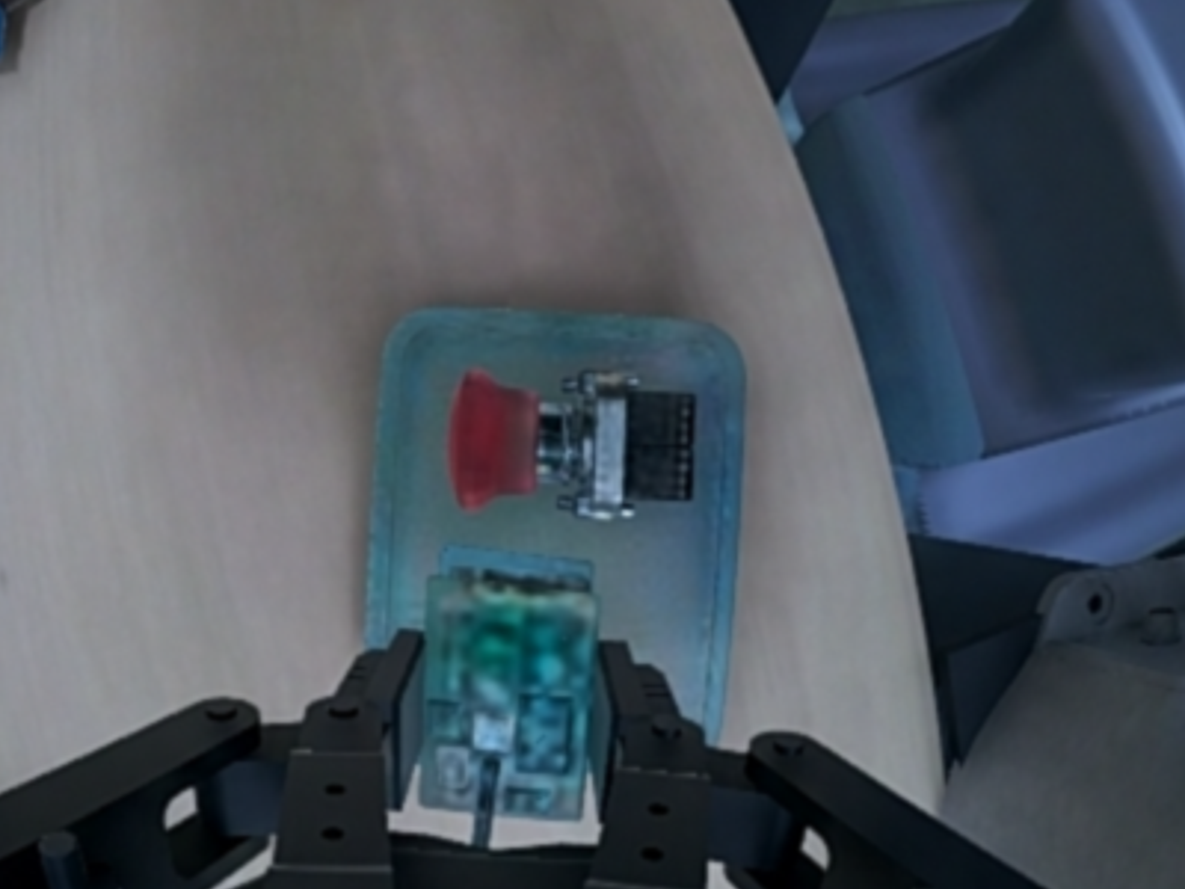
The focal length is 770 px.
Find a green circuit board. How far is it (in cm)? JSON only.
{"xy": [534, 694], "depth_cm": 14.4}
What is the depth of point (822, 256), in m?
0.257
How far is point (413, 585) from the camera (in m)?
0.233
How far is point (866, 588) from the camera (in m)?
0.251
